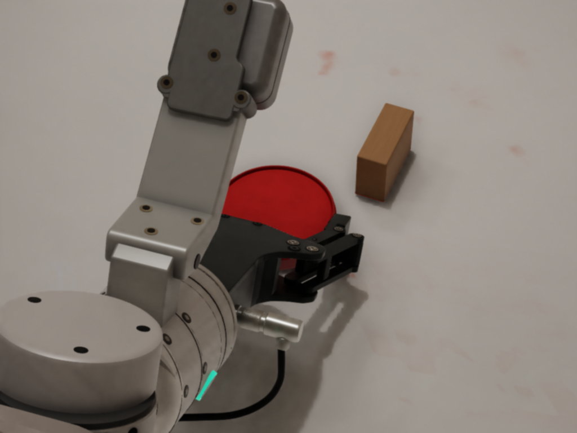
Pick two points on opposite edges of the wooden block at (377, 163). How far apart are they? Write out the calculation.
Physical size ≈ 5.3 cm
Edge pixels: (362, 195), (405, 108)
Size in pixels = √((405 - 362)² + (195 - 108)²) = 97 px
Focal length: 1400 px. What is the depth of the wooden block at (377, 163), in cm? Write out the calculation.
Distance from the camera = focal length · physical size / size in pixels = 1400 · 5.3 / 97 = 76.5 cm
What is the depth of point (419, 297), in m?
0.715
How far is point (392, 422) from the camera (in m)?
0.665
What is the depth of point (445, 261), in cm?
73.1
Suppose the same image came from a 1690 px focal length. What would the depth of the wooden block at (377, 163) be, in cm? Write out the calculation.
Distance from the camera = focal length · physical size / size in pixels = 1690 · 5.3 / 97 = 92.3 cm
